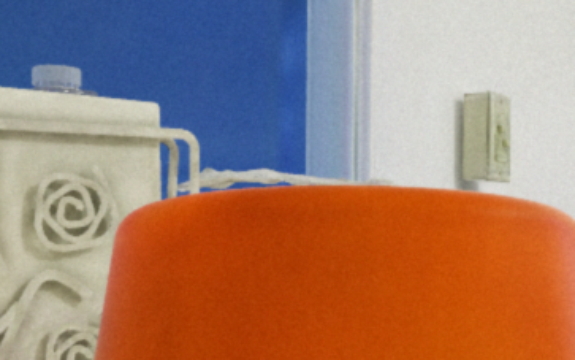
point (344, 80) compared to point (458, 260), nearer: point (458, 260)
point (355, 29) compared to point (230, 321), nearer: point (230, 321)
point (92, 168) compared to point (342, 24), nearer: point (92, 168)
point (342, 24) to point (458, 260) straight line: 116 centimetres
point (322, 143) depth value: 125 centimetres
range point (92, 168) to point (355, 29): 75 centimetres
